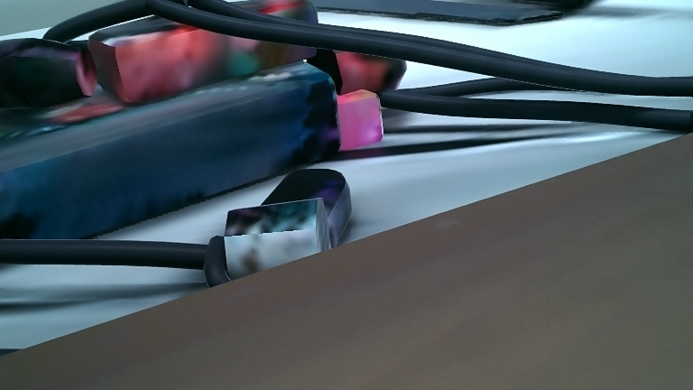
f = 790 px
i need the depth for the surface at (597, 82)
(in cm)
20.1 cm
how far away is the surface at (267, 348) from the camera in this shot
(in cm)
11.1 cm
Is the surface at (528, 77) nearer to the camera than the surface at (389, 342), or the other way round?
the surface at (389, 342)
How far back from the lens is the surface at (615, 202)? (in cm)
13.7 cm
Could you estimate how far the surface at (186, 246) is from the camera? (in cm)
15.5 cm
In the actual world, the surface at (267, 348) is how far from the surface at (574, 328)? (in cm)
4.2 cm
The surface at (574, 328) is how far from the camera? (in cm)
10.7 cm
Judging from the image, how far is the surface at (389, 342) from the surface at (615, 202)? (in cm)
5.3 cm
